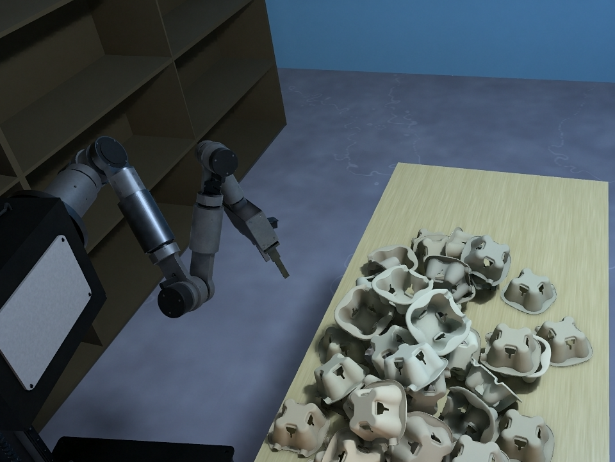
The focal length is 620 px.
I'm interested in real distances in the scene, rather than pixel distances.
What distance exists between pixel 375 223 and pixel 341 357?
0.510 metres

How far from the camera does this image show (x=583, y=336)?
1.165m

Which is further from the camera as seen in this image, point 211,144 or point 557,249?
point 557,249

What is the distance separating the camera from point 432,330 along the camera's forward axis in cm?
112.2

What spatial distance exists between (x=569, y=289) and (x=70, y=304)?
101.5cm

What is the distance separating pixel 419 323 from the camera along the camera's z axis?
1123 millimetres

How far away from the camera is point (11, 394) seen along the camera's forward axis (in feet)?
3.023

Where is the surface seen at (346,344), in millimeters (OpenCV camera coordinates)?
(79, 229, 1243)

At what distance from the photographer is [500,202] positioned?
5.286 feet

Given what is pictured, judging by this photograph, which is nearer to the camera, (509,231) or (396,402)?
(396,402)

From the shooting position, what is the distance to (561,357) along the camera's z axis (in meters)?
1.173

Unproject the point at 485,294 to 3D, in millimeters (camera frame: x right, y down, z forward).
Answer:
(399, 141, 1355)

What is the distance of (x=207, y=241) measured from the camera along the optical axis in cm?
123.1

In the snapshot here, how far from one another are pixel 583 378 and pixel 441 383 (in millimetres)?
326

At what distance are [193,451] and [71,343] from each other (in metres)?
0.697

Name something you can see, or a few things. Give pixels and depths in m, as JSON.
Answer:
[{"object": "beige pulp cup carrier", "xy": [297, 416], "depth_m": 1.119}]

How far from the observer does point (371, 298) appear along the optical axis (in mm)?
1250

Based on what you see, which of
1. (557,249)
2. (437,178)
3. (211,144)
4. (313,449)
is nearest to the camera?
(313,449)
